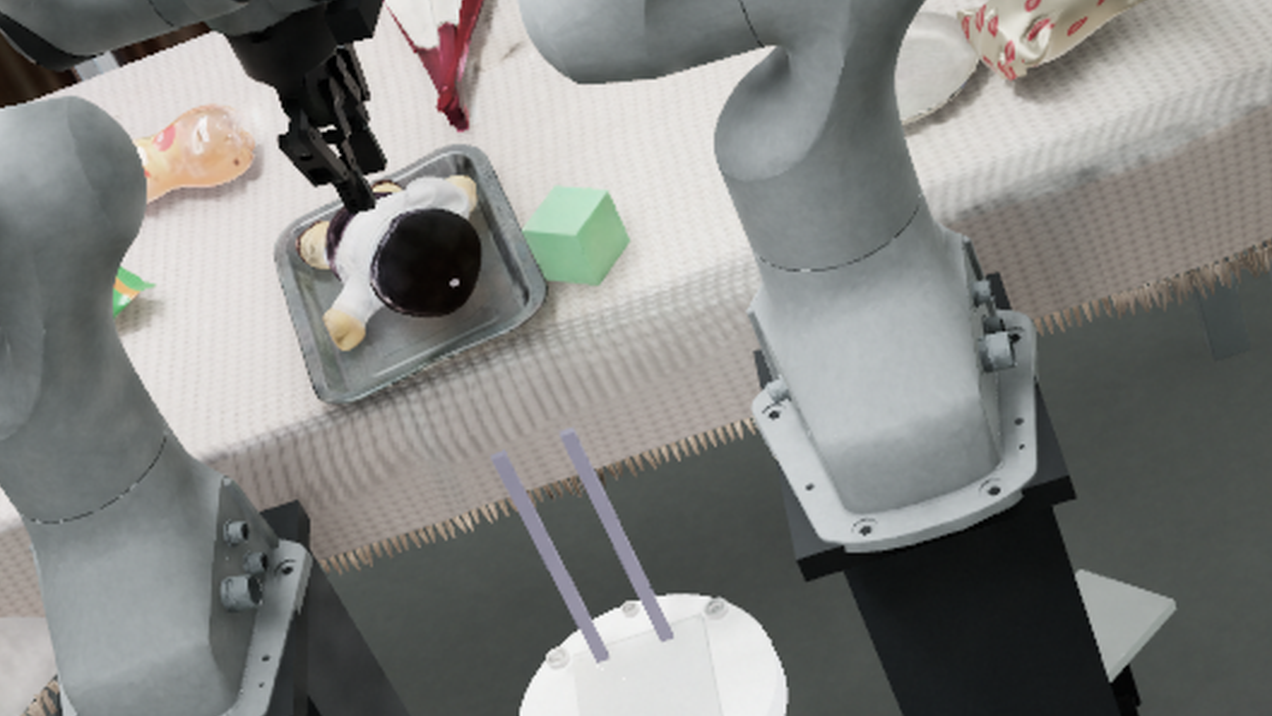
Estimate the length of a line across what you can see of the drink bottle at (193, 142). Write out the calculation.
Real size ≈ 6.4 cm
Edges: (186, 110), (204, 186)
Size in the image = √((204 - 186)² + (186 - 110)²) = 78 px
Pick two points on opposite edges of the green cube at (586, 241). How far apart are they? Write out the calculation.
Real size ≈ 7.0 cm
Edges: (538, 205), (615, 263)
Size in the image = √((615 - 538)² + (263 - 205)²) = 96 px
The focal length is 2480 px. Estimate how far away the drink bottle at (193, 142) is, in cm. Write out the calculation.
Distance from the camera = focal length · real size / size in the image = 2480 · 6.4 / 78 = 203.5 cm
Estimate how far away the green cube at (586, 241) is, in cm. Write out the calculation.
Distance from the camera = focal length · real size / size in the image = 2480 · 7.0 / 96 = 180.8 cm
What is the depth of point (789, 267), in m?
1.482
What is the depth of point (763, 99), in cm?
144.1
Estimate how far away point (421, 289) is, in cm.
179.7
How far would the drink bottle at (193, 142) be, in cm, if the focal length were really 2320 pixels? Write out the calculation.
Distance from the camera = focal length · real size / size in the image = 2320 · 6.4 / 78 = 190.4 cm
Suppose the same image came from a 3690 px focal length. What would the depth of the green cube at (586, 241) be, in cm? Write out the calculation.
Distance from the camera = focal length · real size / size in the image = 3690 · 7.0 / 96 = 269.1 cm
